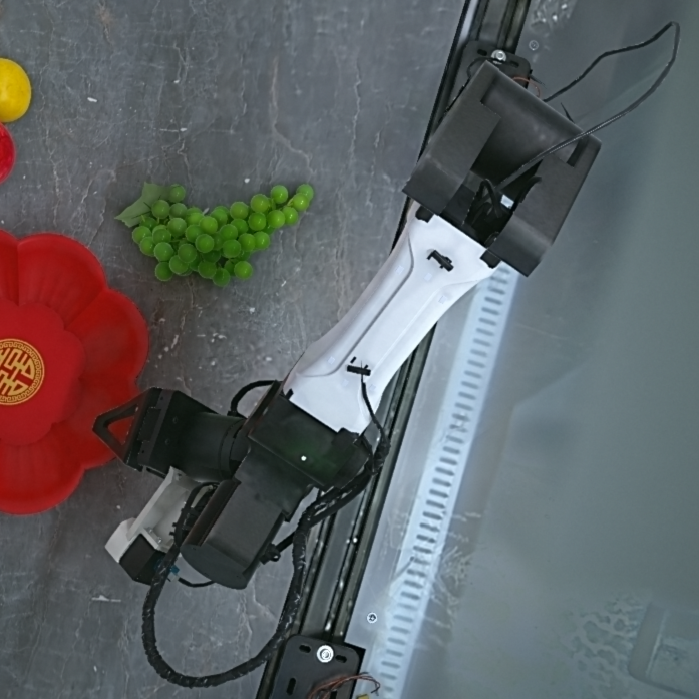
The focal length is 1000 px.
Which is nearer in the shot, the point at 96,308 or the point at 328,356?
the point at 328,356

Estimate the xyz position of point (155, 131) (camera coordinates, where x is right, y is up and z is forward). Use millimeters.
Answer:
(-187, 211, 969)

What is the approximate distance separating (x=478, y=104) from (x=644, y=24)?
21.54 inches

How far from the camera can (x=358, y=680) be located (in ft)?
3.102

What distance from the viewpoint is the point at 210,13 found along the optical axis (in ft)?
3.243

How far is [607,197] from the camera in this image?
1029 mm

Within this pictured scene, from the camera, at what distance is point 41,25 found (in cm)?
96.1

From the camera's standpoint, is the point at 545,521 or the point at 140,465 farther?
the point at 545,521

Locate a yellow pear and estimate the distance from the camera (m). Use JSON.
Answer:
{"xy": [5, 100], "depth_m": 0.905}

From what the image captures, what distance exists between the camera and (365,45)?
3.314 ft

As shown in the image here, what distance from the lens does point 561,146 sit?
57.0 cm

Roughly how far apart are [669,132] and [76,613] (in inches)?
29.83

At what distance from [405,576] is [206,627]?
0.627 ft

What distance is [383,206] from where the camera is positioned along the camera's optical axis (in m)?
0.996

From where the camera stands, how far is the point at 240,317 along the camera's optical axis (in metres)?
0.965

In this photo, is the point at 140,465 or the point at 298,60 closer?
the point at 140,465

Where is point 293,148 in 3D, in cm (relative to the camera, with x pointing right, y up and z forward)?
(-5.6, 19.9, 98.9)

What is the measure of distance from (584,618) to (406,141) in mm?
502
